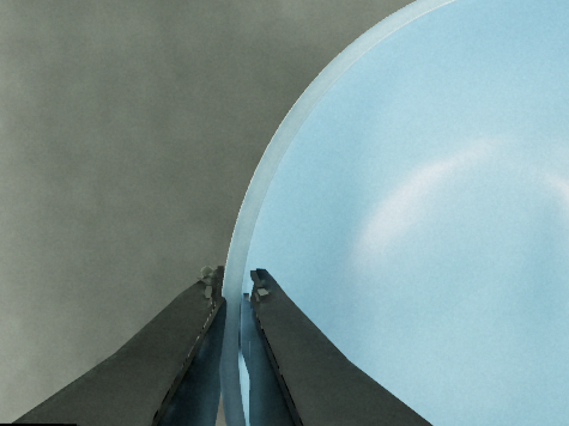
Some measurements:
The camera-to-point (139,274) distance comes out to 0.219m.
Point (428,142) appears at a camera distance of 0.179m.
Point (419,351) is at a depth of 0.181m.
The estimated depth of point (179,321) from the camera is 0.109m.
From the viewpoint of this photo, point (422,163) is 0.181m away.
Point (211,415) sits 0.116m from the camera.
